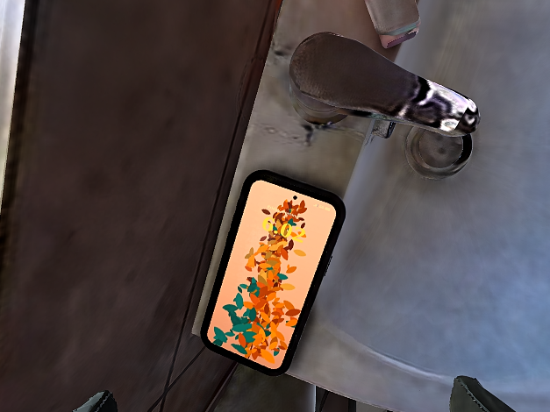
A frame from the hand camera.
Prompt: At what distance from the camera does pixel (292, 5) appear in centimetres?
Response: 24.3

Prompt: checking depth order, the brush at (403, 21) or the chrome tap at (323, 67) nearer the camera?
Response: chrome tap

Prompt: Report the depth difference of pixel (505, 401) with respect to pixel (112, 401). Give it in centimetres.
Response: 15.7

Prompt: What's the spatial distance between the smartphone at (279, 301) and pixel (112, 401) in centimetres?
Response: 18.5

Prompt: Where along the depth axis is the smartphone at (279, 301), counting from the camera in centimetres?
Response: 26.4

